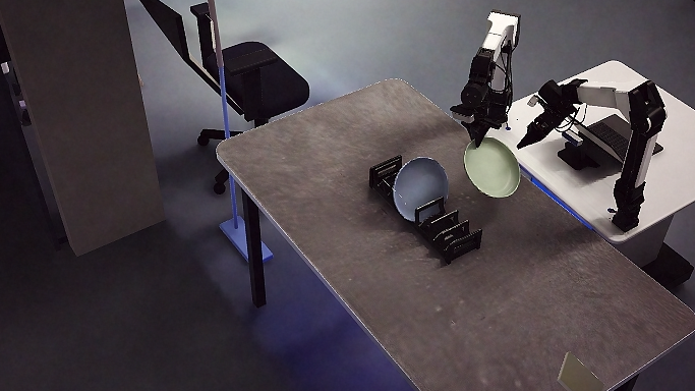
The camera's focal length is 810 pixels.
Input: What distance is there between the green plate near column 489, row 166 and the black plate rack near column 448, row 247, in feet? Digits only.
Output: 1.0
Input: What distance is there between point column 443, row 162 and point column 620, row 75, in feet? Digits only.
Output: 2.8
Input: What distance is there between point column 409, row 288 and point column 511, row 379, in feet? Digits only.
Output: 1.2
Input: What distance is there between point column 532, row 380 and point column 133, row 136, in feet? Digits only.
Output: 6.0
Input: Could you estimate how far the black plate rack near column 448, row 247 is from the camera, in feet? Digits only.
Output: 7.4
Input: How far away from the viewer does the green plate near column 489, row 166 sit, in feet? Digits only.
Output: 7.9
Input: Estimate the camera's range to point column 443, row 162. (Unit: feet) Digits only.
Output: 8.6
